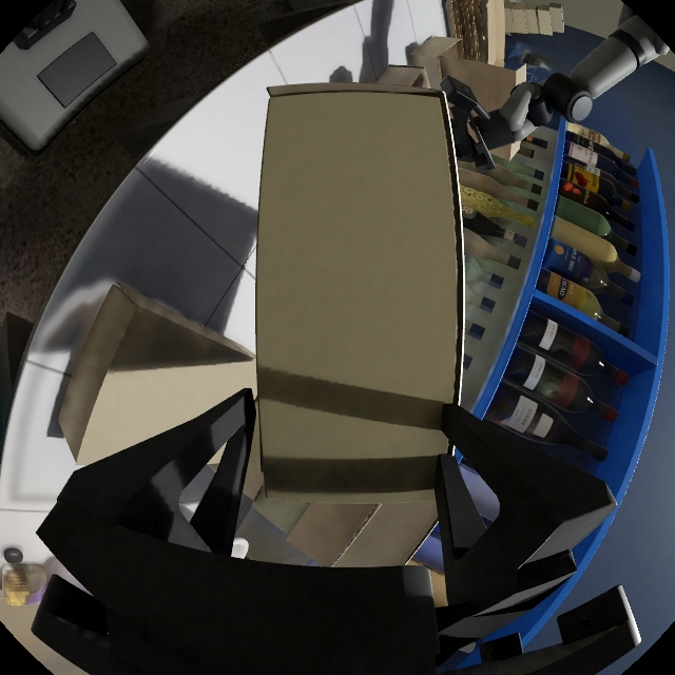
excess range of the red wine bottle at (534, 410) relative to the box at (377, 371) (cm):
39.5
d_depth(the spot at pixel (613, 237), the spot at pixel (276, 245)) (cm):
45.4
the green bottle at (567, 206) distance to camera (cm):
58.6
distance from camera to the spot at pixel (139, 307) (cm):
20.0
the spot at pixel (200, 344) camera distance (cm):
27.2
